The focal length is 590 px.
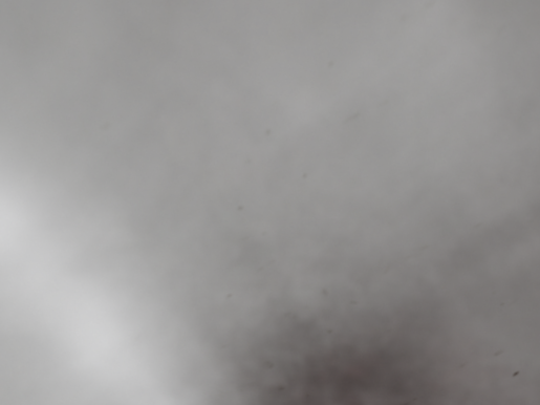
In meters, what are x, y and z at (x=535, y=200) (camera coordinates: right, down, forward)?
(0.077, 0.000, 0.168)

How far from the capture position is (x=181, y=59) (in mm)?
145

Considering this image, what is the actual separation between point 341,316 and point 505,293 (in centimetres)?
5.3

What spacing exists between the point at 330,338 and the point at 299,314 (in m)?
0.015

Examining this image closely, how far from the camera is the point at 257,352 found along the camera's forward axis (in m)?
0.191

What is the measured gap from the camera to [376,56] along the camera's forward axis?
0.146 metres

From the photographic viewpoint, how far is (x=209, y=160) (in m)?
0.158

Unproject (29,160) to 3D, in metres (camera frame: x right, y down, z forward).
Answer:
(-0.061, -0.010, 0.156)

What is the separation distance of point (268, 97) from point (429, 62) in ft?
0.134

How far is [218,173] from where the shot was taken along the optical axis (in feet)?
0.523

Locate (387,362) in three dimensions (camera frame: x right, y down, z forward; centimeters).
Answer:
(4.0, 5.5, 19.6)

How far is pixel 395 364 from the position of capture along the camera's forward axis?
19.7cm

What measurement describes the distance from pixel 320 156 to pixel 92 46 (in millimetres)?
62

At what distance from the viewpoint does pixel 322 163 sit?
0.523 ft

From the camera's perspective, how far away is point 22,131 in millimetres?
152

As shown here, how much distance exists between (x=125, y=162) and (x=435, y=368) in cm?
12.4

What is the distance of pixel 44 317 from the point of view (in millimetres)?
180
